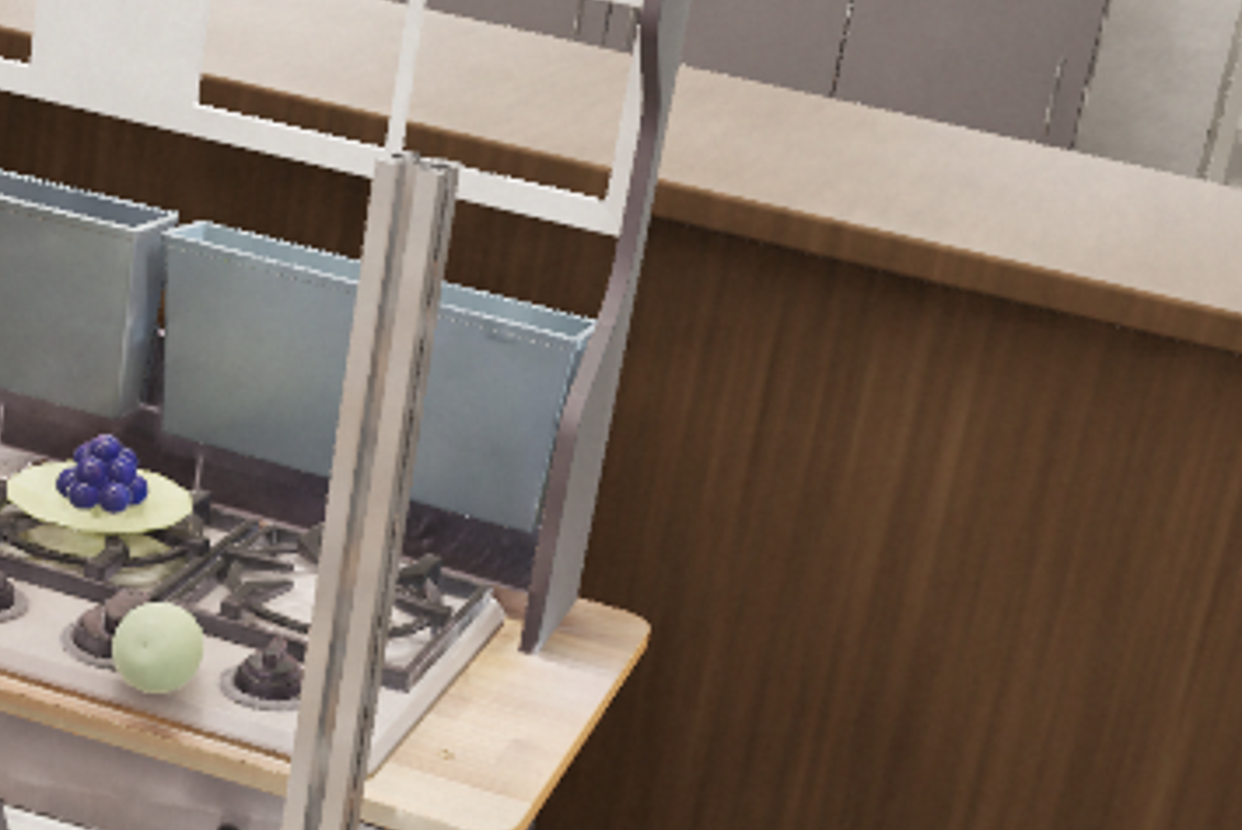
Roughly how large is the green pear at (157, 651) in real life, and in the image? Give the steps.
Physical size ≈ 4.2 cm
Endpoints: (157, 602), (157, 692)
Apparent size = 692 − 602 = 90 px
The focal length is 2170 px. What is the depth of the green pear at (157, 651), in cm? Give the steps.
Depth = focal length × physical size ÷ apparent size = 2170 × 4.2 ÷ 90 = 101.3 cm
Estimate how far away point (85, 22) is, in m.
1.242
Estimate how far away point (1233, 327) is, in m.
1.239
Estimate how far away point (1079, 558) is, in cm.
130.7
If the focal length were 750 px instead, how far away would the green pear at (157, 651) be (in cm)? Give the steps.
Depth = focal length × physical size ÷ apparent size = 750 × 4.2 ÷ 90 = 35.0 cm
